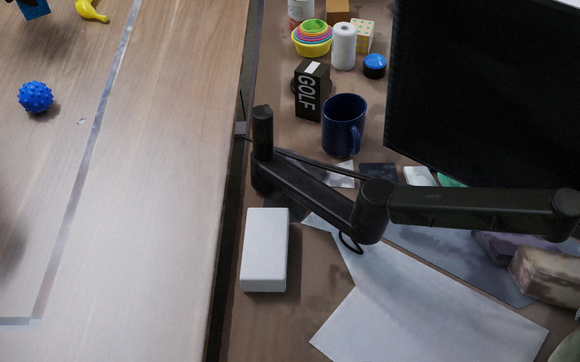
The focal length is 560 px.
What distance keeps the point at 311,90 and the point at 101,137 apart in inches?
16.07

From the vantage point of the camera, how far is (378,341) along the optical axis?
0.840 meters

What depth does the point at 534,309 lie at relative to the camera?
0.866 m

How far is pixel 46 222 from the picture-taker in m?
0.936

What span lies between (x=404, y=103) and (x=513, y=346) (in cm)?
39.4

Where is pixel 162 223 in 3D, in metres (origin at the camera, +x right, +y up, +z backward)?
(-0.212, -0.071, -0.927)

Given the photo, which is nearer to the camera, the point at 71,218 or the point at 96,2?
the point at 71,218

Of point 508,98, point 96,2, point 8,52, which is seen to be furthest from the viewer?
point 96,2

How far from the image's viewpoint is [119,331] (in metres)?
0.808

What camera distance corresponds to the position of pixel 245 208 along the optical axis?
1.006m

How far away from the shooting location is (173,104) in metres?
1.111

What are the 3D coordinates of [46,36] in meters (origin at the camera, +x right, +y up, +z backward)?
(-0.552, 0.328, -1.266)

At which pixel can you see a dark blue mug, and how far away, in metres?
(335, 128), 1.011 metres

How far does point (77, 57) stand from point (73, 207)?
0.417m

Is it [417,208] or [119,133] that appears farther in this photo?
[119,133]

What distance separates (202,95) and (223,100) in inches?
1.86

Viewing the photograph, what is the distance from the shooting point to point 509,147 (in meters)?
0.712

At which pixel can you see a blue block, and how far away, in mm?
[44, 8], 1225 mm

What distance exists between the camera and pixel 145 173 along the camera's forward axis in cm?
99.7

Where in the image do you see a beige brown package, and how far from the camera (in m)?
(554, 271), 0.823 m

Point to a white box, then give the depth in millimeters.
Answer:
[267, 241], 911 millimeters
